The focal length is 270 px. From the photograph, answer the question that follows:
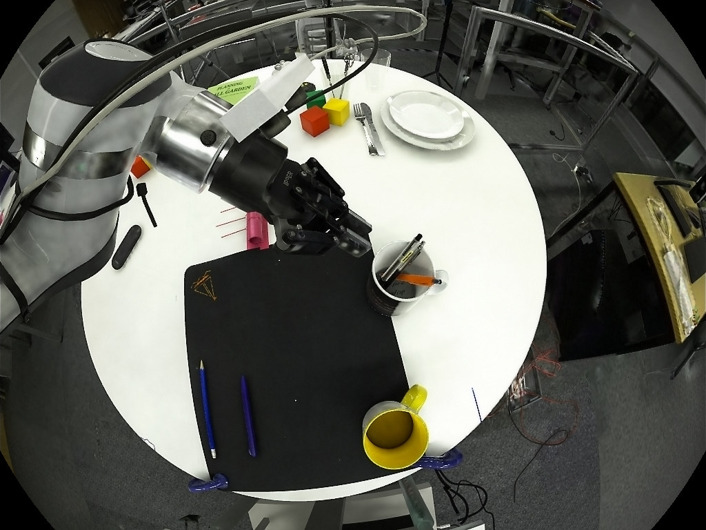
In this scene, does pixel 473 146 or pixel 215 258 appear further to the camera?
pixel 473 146

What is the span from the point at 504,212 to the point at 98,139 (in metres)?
0.623

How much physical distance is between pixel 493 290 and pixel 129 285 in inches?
29.67

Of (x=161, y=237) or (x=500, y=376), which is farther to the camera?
(x=161, y=237)

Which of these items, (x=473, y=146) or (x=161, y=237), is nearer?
(x=161, y=237)

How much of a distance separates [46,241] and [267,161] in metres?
0.186

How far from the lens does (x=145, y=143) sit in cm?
15.6

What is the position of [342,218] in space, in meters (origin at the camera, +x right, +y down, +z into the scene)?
(-0.012, -0.051, 0.298)

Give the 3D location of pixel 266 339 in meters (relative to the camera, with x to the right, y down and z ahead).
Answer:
(-0.143, 0.123, 0.429)

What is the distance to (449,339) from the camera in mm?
424

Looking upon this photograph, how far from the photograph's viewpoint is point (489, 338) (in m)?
0.421

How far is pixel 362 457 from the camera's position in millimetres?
355

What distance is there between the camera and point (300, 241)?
225mm

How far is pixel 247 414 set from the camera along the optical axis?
1.221 feet

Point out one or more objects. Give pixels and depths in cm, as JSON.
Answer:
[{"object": "blue pen", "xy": [245, 394], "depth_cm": 38.5}, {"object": "white cup", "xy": [384, 431], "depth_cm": 36.3}, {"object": "small white plate", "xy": [427, 111], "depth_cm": 61.2}, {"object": "yellow cube", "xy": [339, 108], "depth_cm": 57.0}, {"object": "clear ballpoint", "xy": [409, 251], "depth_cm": 36.8}]

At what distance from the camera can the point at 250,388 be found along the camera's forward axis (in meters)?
0.398

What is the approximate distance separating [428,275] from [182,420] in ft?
1.618

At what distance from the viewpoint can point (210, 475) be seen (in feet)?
1.097
